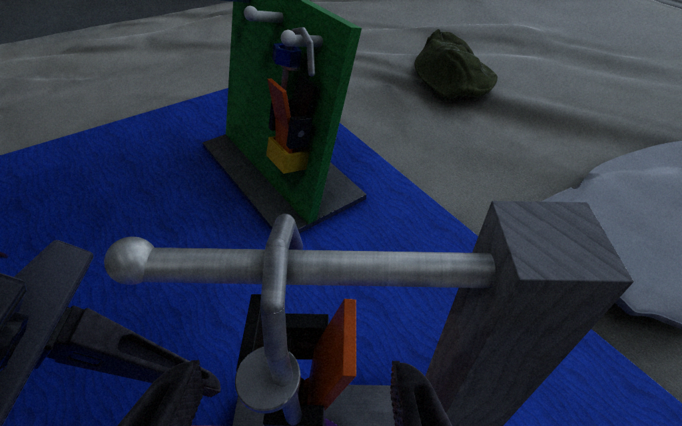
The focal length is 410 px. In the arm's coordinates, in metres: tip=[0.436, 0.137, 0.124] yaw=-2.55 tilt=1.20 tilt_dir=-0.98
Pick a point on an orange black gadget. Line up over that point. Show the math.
Orange black gadget: at (289, 117)
Spot straight below the gripper: (302, 417)
Error right in the image ≈ -0.030 m
Error up in the image ≈ 0.236 m
Image right, in the arm's axes = (cos(yaw), sin(yaw)) = (cos(-2.55), sin(-2.55)) = (-0.830, -0.558)
Image up, in the arm's axes = (-sin(yaw), cos(yaw)) = (0.558, -0.830)
Move = error right × image right + error up × image up = -0.030 × (-0.830, -0.558) + 0.236 × (0.558, -0.830) = (0.157, -0.179) m
New position = tip + move = (0.436, 0.137) + (0.157, -0.179) = (0.593, -0.042) m
Length of the move = √(0.157² + (-0.179)²) = 0.238 m
Already lined up (within 0.02 m)? 0.238 ≥ 0.02, so no
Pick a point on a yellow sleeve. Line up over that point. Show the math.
Yellow sleeve: at (283, 158)
Spot straight below the gripper: (302, 417)
Error right in the image ≈ -0.038 m
Error up in the image ≈ 0.230 m
Image right, in the arm's axes = (cos(yaw), sin(yaw)) = (cos(-2.55), sin(-2.55)) = (-0.830, -0.558)
Image up, in the arm's axes = (-sin(yaw), cos(yaw)) = (0.558, -0.830)
Move = error right × image right + error up × image up = -0.038 × (-0.830, -0.558) + 0.230 × (0.558, -0.830) = (0.160, -0.170) m
New position = tip + move = (0.436, 0.137) + (0.160, -0.170) = (0.596, -0.033) m
Length of the move = √(0.160² + (-0.170)²) = 0.233 m
Already lined up (within 0.02 m)? 0.233 ≥ 0.02, so no
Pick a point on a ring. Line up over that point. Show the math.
Ring: at (287, 59)
Spot straight below the gripper: (302, 417)
Error right in the image ≈ -0.031 m
Error up in the image ≈ 0.262 m
Image right, in the arm's axes = (cos(yaw), sin(yaw)) = (cos(-2.55), sin(-2.55)) = (-0.830, -0.558)
Image up, in the arm's axes = (-sin(yaw), cos(yaw)) = (0.558, -0.830)
Move = error right × image right + error up × image up = -0.031 × (-0.830, -0.558) + 0.262 × (0.558, -0.830) = (0.172, -0.200) m
New position = tip + move = (0.436, 0.137) + (0.172, -0.200) = (0.608, -0.063) m
Length of the move = √(0.172² + (-0.200)²) = 0.264 m
Already lined up (within 0.02 m)? 0.264 ≥ 0.02, so no
